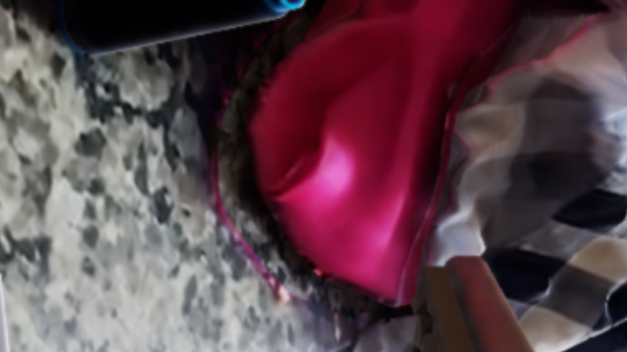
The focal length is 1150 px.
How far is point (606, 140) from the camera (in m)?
0.295
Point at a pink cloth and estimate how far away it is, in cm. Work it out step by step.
Position in the image: (348, 180)
Edges: (264, 78), (450, 150)
Apparent size = sqrt((450 - 264)^2 + (150 - 78)^2) = 199 px
Physical size: about 5.5 cm
Depth = focal length * physical size / apparent size = 1150 * 5.5 / 199 = 31.8 cm
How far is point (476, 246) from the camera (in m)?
0.324
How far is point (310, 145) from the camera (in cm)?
30.3
